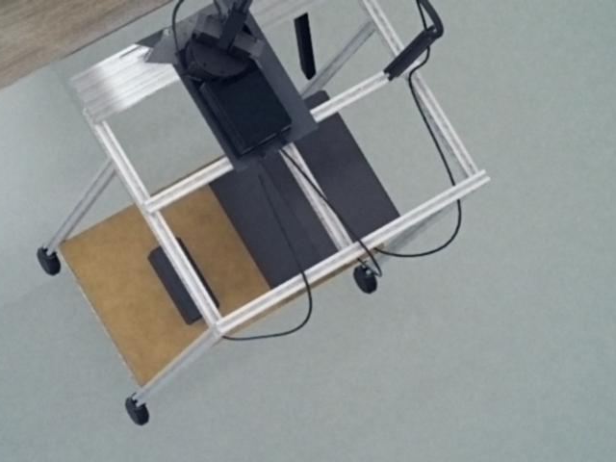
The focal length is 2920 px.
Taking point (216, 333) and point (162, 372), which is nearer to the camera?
point (216, 333)

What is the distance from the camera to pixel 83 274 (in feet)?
16.067

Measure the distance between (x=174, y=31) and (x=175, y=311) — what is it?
0.696 meters

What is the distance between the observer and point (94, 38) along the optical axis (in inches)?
173.89

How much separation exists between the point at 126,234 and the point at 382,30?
0.650m

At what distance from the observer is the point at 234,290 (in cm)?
495.7

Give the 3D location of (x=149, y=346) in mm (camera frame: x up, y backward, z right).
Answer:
(-194, -4897, -265)

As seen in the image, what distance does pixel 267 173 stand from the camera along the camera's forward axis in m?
4.705

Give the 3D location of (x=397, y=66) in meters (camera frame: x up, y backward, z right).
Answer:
(0.251, -4.475, 0.138)

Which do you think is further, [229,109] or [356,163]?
[356,163]

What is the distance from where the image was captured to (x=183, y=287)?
4897mm

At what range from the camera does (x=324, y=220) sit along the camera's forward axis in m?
4.462

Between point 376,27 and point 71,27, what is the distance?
19.31 inches

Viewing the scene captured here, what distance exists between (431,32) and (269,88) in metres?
0.267

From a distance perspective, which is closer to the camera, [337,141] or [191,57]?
[191,57]

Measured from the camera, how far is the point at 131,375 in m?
4.904

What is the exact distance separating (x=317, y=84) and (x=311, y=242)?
0.331 m

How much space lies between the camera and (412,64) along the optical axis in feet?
14.867

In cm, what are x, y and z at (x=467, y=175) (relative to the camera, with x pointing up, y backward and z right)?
(8.6, -453.8, 24.7)

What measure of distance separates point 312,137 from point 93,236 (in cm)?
44.1

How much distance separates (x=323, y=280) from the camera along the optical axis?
196.90 inches
